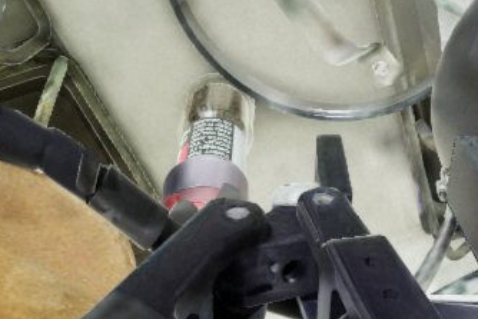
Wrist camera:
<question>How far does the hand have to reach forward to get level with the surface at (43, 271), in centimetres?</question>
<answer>about 14.7cm</answer>
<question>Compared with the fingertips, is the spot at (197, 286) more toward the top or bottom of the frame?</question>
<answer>bottom</answer>
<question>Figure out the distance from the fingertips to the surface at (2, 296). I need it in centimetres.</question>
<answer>about 31.4cm</answer>
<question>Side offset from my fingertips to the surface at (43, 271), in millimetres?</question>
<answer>185mm left</answer>
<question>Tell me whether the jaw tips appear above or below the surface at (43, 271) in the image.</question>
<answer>above</answer>
